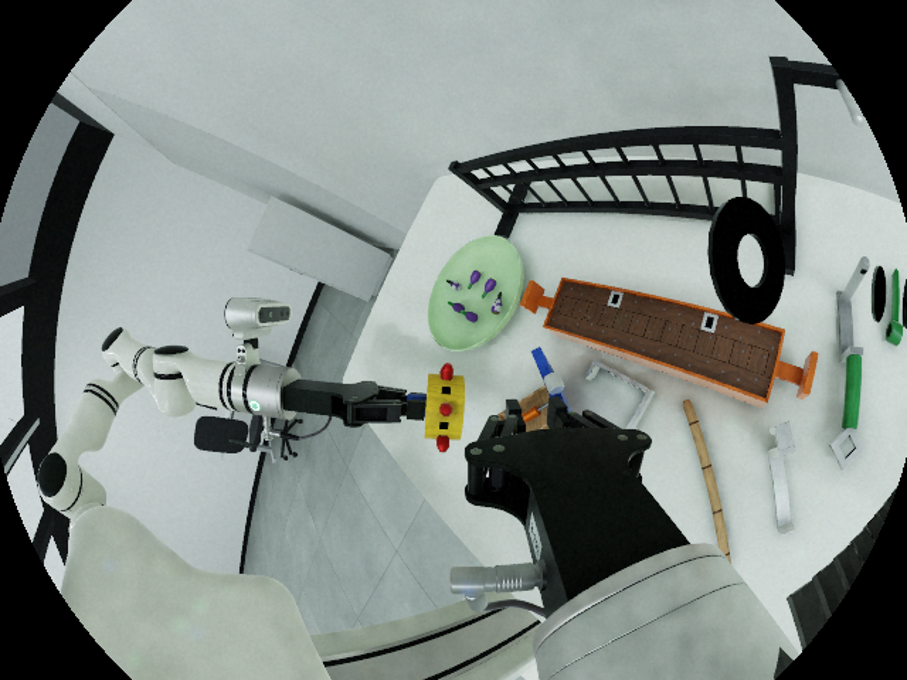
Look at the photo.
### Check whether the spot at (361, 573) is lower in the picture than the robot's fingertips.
yes

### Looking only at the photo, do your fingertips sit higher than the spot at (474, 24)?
no

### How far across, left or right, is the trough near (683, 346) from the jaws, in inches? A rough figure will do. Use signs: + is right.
+6

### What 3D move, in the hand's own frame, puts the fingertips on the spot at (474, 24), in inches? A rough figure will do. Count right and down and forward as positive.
[-1, -16, +5]

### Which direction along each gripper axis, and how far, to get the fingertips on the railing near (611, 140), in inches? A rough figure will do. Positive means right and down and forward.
[+4, -9, +3]

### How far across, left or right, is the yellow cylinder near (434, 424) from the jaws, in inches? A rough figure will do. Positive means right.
-3

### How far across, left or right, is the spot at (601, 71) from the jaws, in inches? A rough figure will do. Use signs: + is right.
+5

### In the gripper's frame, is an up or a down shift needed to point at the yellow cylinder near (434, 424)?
down

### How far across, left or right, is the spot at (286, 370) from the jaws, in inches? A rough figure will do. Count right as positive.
-9

